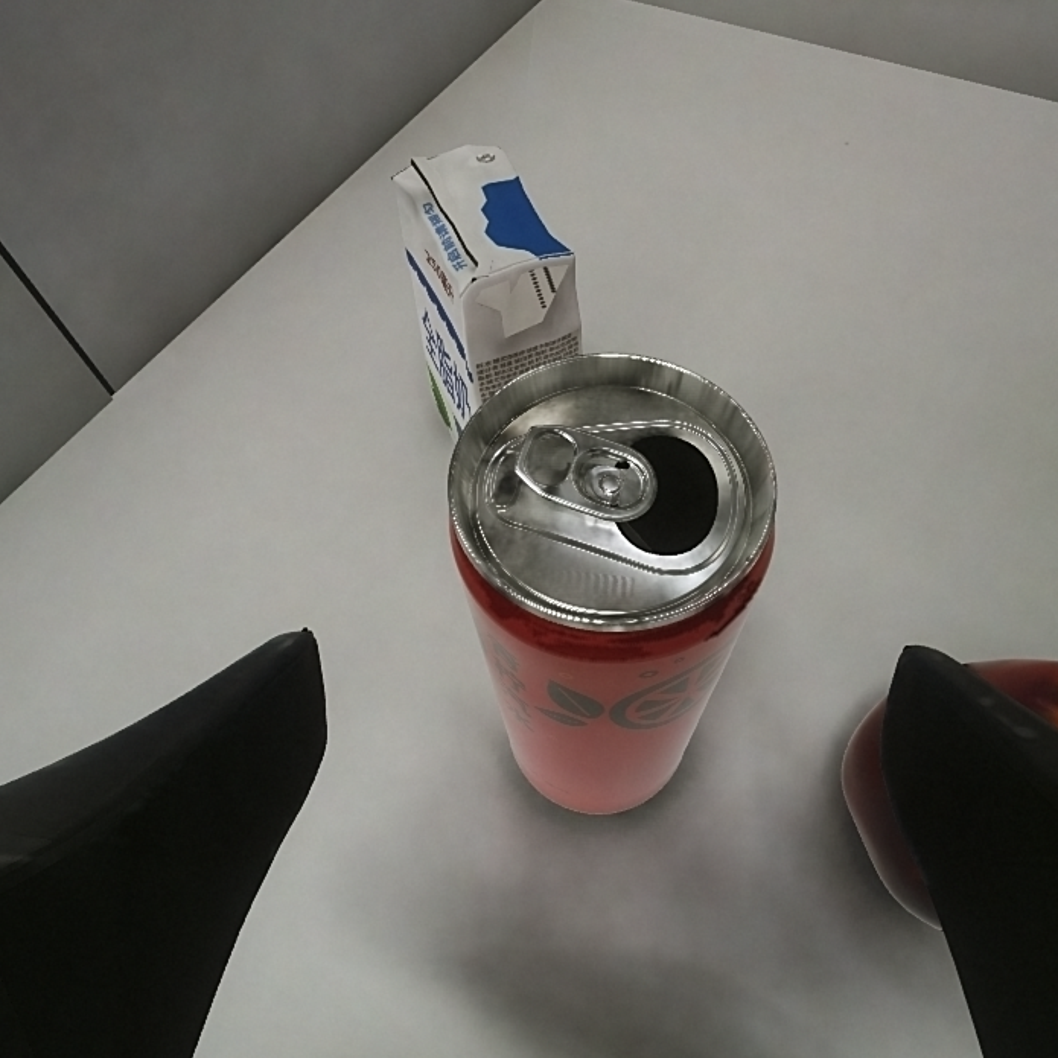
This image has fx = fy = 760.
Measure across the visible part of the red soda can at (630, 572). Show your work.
Actual size ≈ 5.1 cm
Opposite edges: (473, 620), (774, 529)
Size in the image = sqrt((774 - 473)^2 + (620 - 529)^2) = 314 px
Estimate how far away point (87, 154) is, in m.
0.276
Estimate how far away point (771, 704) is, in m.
0.252
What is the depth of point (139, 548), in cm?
28.8
